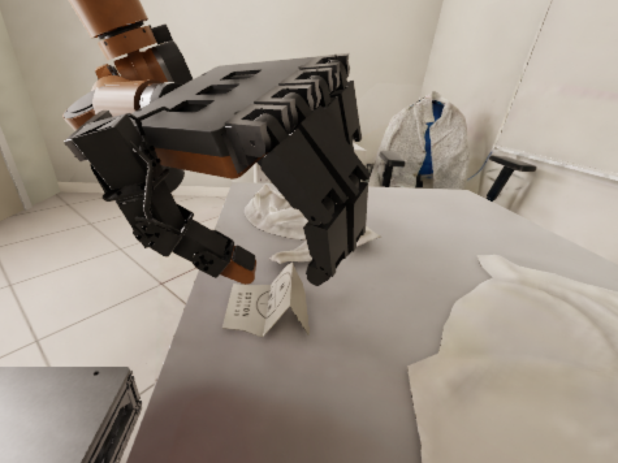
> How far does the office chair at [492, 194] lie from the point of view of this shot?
Maybe 1.440 metres.
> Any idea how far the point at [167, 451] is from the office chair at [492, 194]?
The distance is about 1.632 metres.
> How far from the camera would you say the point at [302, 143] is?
0.167 metres.
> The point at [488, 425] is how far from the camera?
Maybe 0.197 metres.
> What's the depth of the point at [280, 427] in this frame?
It's 0.182 metres away.
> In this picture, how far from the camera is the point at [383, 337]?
0.265 metres or so.
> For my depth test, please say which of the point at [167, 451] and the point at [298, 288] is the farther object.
Looks like the point at [298, 288].
